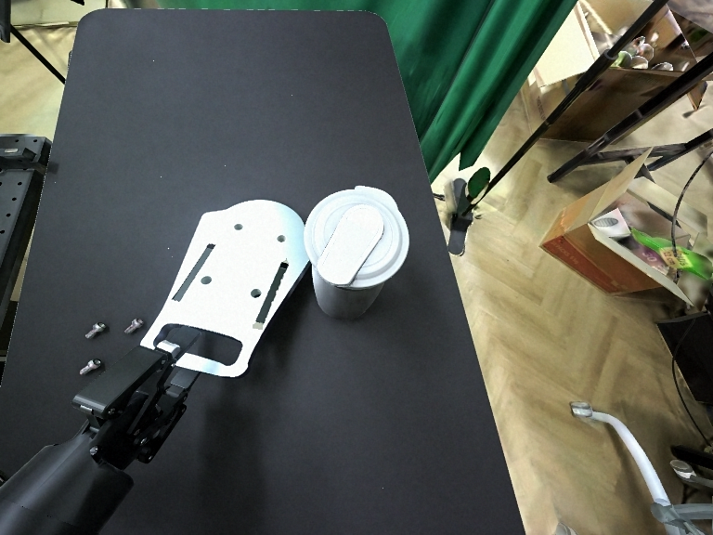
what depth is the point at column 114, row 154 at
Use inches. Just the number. 18.4
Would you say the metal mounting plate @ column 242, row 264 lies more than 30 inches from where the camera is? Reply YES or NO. NO
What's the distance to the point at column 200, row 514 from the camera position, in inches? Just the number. 13.0
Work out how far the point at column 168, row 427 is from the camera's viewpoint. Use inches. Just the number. 11.3
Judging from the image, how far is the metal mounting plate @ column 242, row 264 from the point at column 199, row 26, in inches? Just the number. 24.0
